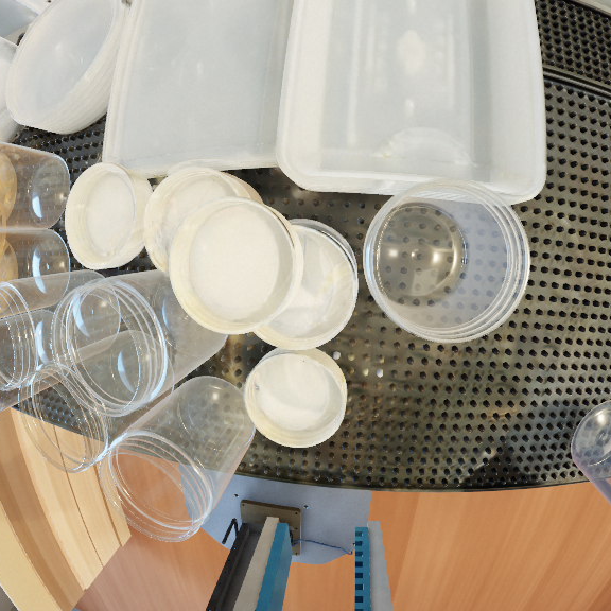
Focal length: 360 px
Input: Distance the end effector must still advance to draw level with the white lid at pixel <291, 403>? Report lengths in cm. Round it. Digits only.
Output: 13
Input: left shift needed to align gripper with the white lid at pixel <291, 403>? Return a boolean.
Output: true
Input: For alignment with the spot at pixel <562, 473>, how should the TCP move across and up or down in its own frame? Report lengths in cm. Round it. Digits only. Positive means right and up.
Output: [18, -9]
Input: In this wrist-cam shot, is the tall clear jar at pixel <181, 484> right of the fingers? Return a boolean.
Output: false
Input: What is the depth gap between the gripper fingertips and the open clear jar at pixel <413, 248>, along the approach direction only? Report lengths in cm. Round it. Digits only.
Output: 13
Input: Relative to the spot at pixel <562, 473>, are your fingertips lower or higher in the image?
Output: lower
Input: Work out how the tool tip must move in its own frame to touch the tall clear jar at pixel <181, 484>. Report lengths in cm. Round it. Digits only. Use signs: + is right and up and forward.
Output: [-7, -1, 3]
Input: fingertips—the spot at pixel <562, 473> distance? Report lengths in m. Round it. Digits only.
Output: 0.23
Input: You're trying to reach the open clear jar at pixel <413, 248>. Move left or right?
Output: right
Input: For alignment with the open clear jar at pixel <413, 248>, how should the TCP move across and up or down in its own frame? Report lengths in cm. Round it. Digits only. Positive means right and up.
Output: [4, 8]
